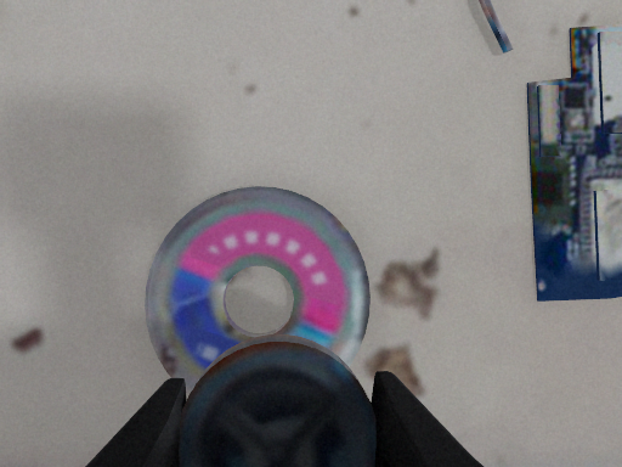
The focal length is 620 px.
Operator: Depth of the spot at pixel (x=594, y=234) from the viewer?
Robot: 6.6 in
Operator: Tell me which of the spot at pixel (x=248, y=426) and the spot at pixel (x=323, y=273) sits nearer to the lens.
Robot: The spot at pixel (x=248, y=426)
Operator: The spot at pixel (x=261, y=349) vs the spot at pixel (x=542, y=193): is the first one farther from the camera? Return a boolean.
Robot: False
Operator: Tell me the distance from the camera to the spot at pixel (x=228, y=195).
Robot: 6.1 in
Operator: how far away is the spot at pixel (x=235, y=417) from the spot at pixel (x=261, y=349)
Robot: 0.5 in
Operator: Estimate how far from the lens the spot at pixel (x=235, y=417) is.
Robot: 4.2 in
Operator: Estimate the distance that separates the spot at pixel (x=542, y=193) and the spot at pixel (x=248, y=426).
Robot: 4.1 in
Operator: How far from the spot at pixel (x=594, y=234) is the spot at pixel (x=228, y=195)?
Robot: 3.9 in
